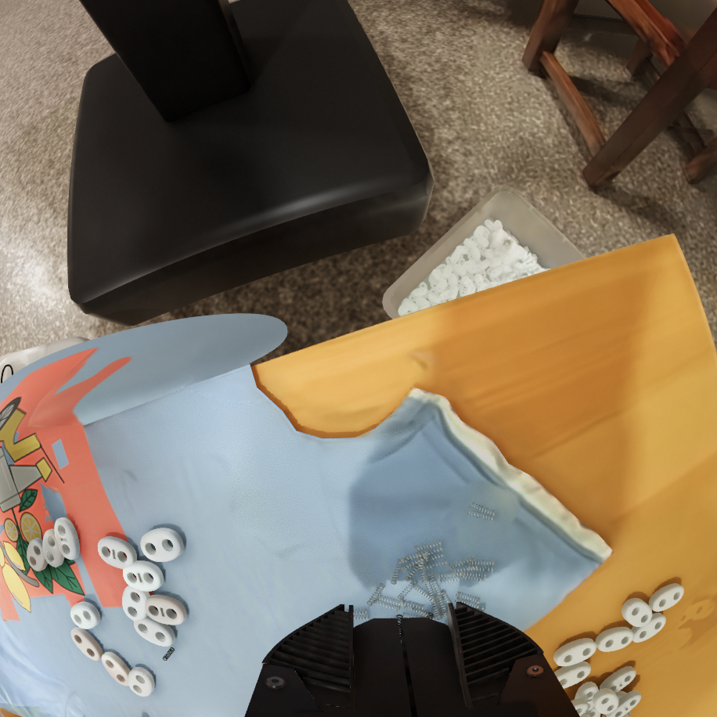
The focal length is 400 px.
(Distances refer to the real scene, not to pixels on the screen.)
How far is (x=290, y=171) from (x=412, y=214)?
18.4cm

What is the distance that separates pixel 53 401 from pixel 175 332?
11.0 cm

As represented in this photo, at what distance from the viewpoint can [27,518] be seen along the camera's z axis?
15.6 centimetres

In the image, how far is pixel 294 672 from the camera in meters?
0.08

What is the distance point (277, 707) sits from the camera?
0.212 ft

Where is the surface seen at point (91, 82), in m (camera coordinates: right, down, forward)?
(-0.541, -0.545, 0.525)

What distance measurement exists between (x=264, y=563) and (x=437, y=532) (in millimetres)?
73

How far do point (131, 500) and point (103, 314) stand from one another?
1.588 ft

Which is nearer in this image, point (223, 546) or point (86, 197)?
point (223, 546)

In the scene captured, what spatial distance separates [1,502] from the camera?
15.7 cm

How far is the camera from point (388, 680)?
0.260ft

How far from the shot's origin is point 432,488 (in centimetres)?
14.8

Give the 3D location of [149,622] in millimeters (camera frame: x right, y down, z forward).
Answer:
(-102, 127, 142)

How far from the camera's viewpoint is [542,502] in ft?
0.47

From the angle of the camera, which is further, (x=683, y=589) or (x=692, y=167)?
(x=692, y=167)

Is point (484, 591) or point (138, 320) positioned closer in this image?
point (484, 591)

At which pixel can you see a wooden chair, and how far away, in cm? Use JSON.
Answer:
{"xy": [694, 43], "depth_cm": 27.8}

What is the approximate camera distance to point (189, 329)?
27.5cm
